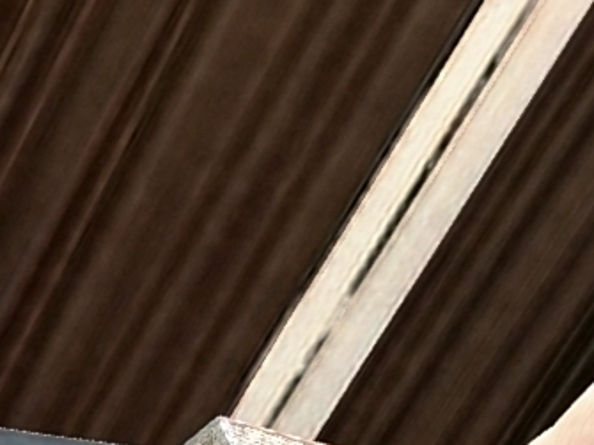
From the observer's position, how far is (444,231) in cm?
195.7

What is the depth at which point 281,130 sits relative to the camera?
1885mm

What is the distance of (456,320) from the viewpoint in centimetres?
205.8

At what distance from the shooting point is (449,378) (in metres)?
2.110

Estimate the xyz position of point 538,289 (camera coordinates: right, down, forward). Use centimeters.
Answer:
(19.8, 5.5, 207.4)

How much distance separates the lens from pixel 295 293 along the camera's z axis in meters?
1.995

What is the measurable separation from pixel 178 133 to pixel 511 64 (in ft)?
0.826

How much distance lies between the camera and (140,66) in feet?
5.982

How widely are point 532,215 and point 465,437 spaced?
0.861ft

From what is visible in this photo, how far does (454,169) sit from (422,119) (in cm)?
5.3

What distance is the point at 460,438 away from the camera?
2177 mm

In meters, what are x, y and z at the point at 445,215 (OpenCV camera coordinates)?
(0.115, -0.005, 1.948)

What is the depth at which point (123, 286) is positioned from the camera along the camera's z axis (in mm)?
1958

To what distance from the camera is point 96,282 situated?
76.71 inches

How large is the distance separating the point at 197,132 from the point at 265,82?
64 millimetres

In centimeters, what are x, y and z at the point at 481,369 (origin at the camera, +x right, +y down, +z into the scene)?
(15.4, 12.3, 211.7)

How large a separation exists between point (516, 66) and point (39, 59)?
0.352m
